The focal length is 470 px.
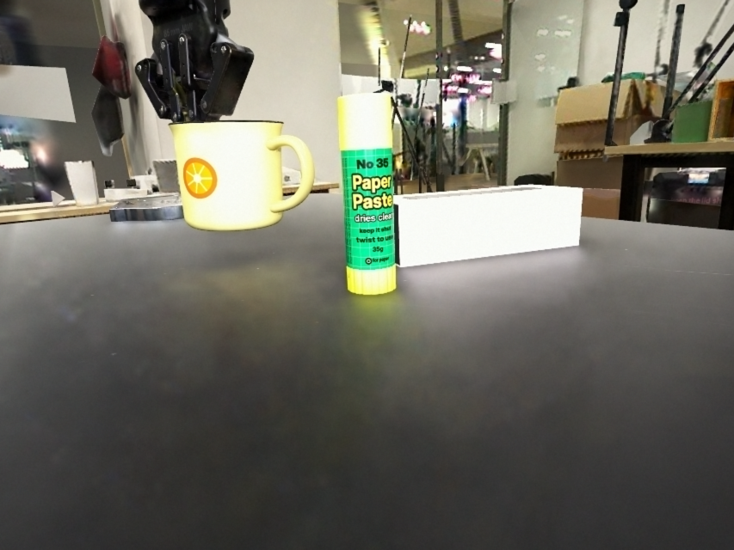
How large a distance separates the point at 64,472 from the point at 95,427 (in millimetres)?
23

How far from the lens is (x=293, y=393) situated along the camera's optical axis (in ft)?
0.553

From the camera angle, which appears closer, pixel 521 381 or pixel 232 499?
pixel 232 499

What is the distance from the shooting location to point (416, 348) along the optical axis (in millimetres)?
203

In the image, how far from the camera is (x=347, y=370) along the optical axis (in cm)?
18.5

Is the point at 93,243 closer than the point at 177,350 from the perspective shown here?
No

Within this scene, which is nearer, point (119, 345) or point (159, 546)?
point (159, 546)

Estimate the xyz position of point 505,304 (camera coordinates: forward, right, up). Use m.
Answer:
(0.255, 0.073, -0.016)

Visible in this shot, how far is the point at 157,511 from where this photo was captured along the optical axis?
0.113 m

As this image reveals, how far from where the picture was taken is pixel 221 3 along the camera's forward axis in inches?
15.03

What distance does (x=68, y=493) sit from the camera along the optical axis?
120 mm

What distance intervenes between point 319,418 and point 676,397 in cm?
11.6

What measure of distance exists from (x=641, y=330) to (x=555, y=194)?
179mm

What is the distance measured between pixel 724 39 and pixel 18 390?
1.723 meters

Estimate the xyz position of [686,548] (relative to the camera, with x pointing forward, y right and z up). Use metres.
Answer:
(0.101, 0.065, -0.056)

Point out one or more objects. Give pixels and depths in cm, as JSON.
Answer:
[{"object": "silver metal plate", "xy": [127, 212], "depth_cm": 69.4}, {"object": "green glue stick", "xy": [371, 244], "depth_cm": 27.3}, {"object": "yellow mug", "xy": [232, 159], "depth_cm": 36.1}]

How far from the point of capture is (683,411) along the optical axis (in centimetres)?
15.1

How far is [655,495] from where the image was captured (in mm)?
116
